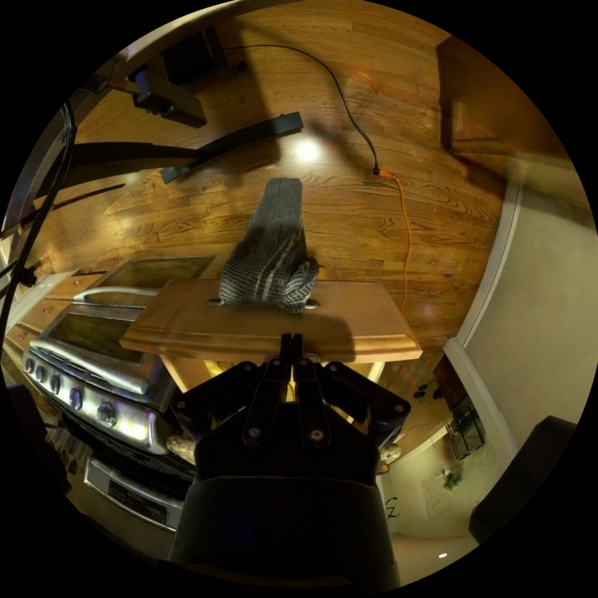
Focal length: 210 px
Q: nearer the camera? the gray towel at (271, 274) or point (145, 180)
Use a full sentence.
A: Of the gray towel at (271, 274) and point (145, 180), the one in front from the camera's view is the gray towel at (271, 274).
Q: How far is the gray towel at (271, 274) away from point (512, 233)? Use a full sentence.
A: The distance of the gray towel at (271, 274) from point (512, 233) is about 64.7 inches.
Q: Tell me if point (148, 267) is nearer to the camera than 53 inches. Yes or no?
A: yes
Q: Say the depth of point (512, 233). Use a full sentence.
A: From where the picture was taken, point (512, 233) is about 33.1 inches away.
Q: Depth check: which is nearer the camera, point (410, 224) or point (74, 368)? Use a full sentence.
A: Between point (410, 224) and point (74, 368), the one closer to the camera is point (74, 368).
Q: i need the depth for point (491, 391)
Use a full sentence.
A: Seen from the camera, point (491, 391) lies at a depth of 38.6 inches.
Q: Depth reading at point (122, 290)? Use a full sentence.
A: The camera sees point (122, 290) at a depth of 20.0 inches.
